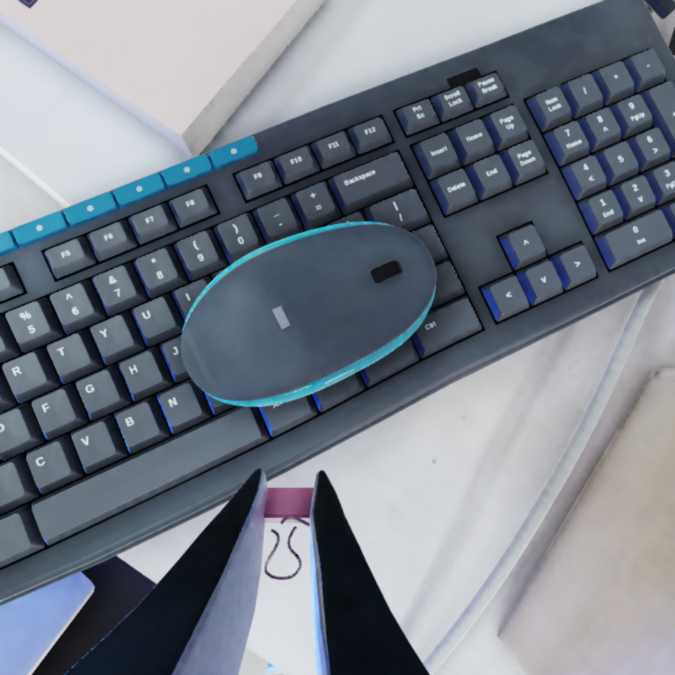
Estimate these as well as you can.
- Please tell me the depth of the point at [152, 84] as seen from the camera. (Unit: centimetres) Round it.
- Depth: 18 cm.
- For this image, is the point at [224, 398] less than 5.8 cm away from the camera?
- Nope.
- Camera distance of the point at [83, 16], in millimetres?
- Somewhere near 180 mm.
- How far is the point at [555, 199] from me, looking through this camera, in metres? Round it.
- 0.19 m, roughly.
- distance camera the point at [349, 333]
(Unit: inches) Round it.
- Estimated at 5 in.
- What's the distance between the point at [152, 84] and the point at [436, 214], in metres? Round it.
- Roughly 0.14 m.
